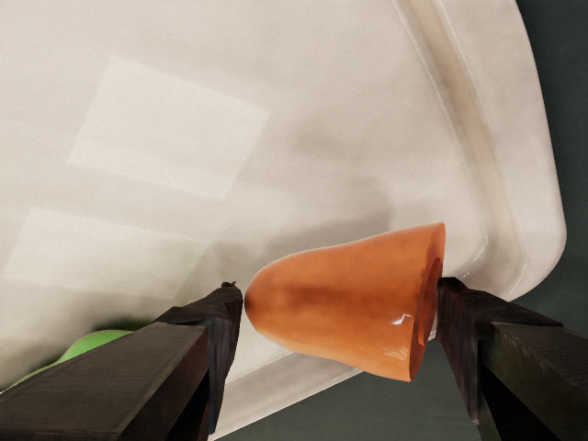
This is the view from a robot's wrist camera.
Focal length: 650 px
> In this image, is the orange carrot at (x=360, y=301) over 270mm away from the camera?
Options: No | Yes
No
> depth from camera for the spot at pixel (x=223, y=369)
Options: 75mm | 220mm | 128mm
128mm
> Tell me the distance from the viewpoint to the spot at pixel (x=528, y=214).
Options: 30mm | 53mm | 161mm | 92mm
161mm
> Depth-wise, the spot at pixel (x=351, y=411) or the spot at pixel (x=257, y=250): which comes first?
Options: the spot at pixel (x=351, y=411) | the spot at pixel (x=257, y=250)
the spot at pixel (x=257, y=250)
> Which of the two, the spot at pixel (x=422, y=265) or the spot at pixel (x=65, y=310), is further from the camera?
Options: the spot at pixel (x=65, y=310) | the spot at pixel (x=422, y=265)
the spot at pixel (x=65, y=310)
